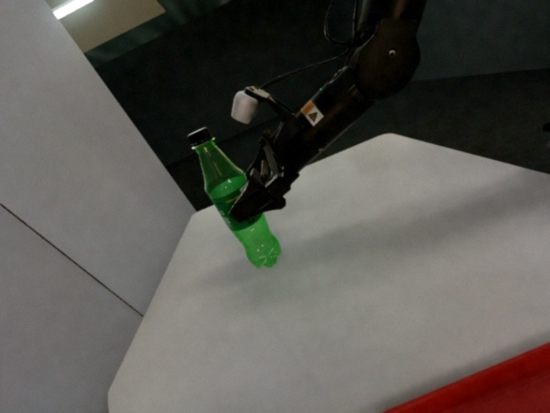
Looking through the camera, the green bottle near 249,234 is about 12.4 inches away.
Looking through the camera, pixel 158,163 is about 24.8 inches away.
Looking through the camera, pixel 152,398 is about 10.0 inches away.
